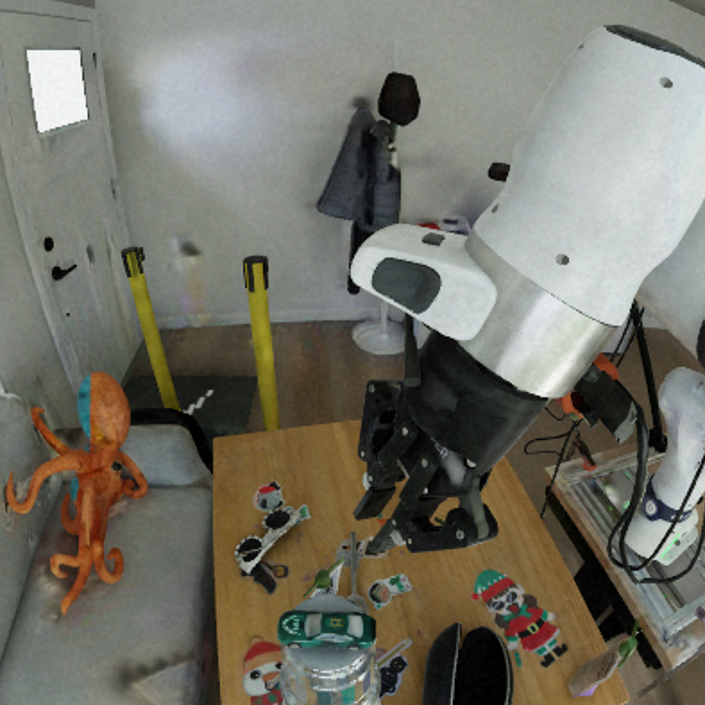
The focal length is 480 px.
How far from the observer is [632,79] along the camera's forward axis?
0.143 meters

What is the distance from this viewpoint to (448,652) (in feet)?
1.428

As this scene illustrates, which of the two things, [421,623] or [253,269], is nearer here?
[421,623]

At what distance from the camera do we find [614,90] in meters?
0.148

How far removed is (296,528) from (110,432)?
78.0 cm

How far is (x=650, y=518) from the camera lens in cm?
80.3

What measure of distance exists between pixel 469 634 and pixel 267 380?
1.252 m

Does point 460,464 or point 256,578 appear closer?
point 460,464

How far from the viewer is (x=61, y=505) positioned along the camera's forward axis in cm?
127.3

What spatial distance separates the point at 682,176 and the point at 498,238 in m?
0.085

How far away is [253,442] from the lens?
0.818m

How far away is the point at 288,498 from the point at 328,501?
0.204 ft

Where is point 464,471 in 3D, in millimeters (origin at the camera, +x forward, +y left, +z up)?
(254, -62, -64)

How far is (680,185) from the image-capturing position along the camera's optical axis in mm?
152

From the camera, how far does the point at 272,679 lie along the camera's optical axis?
1.529ft

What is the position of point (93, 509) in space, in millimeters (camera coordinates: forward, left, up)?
(1084, 685, -394)

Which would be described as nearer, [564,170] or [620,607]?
[564,170]
